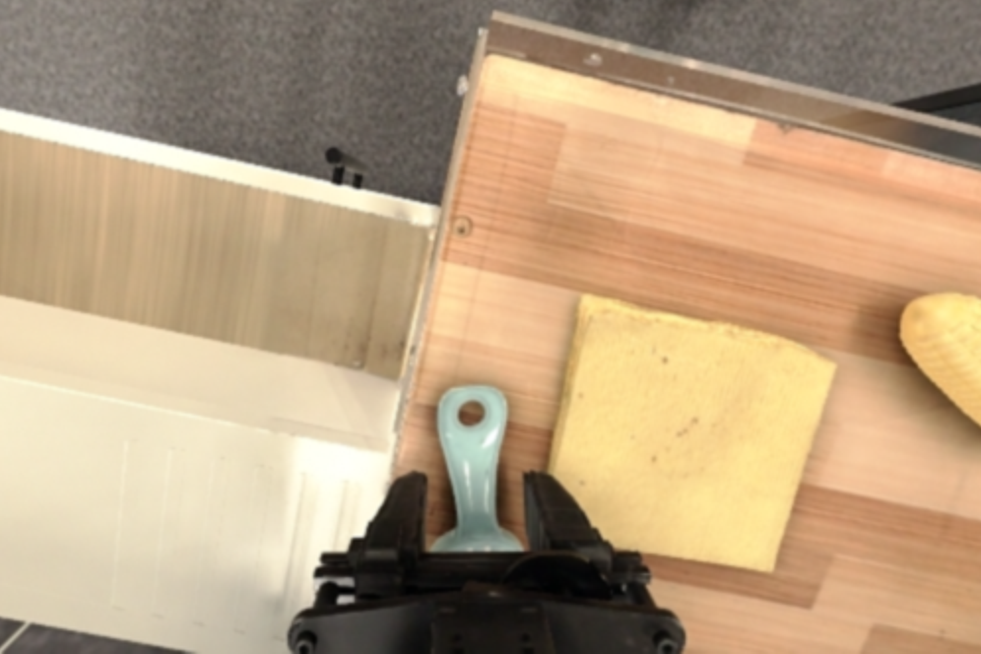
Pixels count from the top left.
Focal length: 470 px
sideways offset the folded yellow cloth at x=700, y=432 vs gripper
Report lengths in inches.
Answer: right 3.7 in
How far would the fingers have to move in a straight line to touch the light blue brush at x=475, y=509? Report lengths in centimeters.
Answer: 1.2 cm
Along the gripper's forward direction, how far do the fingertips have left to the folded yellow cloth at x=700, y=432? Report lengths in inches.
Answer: 0.5 in
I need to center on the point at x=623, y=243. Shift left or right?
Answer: right
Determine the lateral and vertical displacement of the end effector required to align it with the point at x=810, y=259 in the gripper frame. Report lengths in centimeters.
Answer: right 13.4 cm; up 9.3 cm
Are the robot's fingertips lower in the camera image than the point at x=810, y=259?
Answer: yes
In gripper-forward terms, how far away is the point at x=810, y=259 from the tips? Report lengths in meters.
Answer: 0.014 m
